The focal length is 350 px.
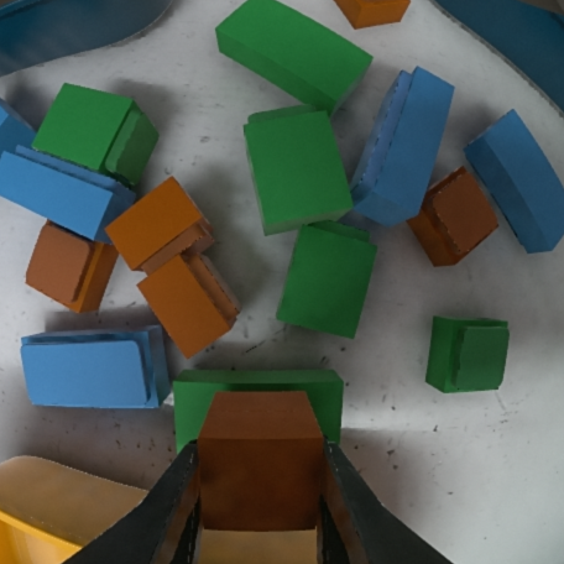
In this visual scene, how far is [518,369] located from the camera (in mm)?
157

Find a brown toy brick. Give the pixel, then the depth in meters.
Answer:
[261,454], 0.081 meters

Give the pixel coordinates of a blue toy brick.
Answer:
(92, 193)

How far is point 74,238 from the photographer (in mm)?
120

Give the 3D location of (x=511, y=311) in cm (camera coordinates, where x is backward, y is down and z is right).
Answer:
(-15.7, 1.6, 12.1)

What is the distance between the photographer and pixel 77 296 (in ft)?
0.404

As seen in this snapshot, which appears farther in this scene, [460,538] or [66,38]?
[460,538]

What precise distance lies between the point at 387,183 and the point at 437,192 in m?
0.030

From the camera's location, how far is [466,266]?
155 mm

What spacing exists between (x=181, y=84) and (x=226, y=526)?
0.180 meters

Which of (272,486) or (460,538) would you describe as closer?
(272,486)

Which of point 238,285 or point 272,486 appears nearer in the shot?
point 272,486

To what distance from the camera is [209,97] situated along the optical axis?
0.147 metres

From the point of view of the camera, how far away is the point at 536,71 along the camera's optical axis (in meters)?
0.141

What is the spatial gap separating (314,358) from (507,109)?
0.176 m

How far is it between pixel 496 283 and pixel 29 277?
0.217m

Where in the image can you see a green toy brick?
(296, 178)

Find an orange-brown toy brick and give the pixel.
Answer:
[177, 299]

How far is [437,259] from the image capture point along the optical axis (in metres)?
0.146

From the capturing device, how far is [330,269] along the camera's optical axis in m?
0.134

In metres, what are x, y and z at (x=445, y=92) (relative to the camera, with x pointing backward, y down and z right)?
(-0.121, -0.078, 0.071)
